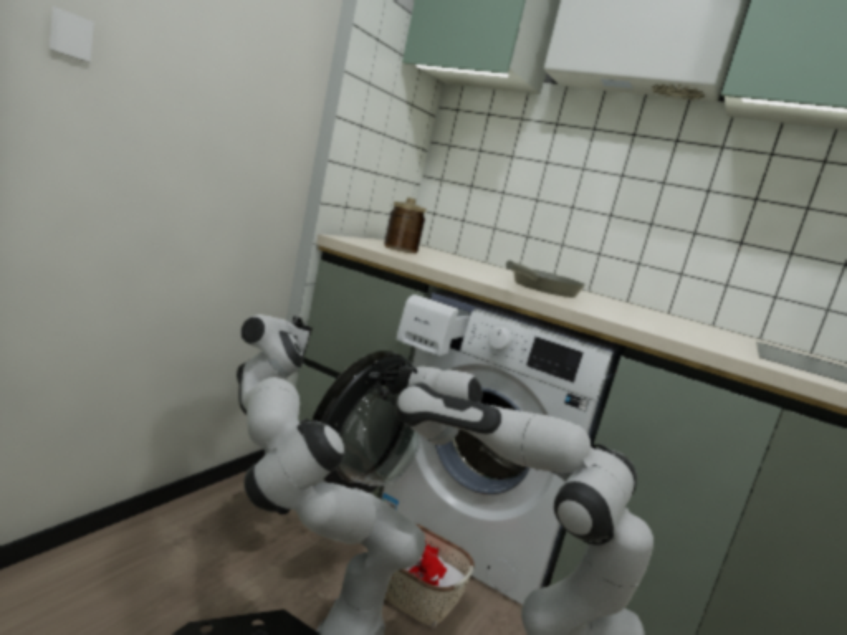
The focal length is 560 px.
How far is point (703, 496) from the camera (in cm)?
144.1
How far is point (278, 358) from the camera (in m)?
1.426
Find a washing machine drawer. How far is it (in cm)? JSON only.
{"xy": [424, 333], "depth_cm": 165.3}
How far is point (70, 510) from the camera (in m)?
1.543
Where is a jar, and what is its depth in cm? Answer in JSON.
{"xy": [406, 229], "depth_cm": 202.1}
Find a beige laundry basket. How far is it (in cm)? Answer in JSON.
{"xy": [401, 596], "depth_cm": 155.7}
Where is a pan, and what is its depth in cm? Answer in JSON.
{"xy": [564, 288], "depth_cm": 178.4}
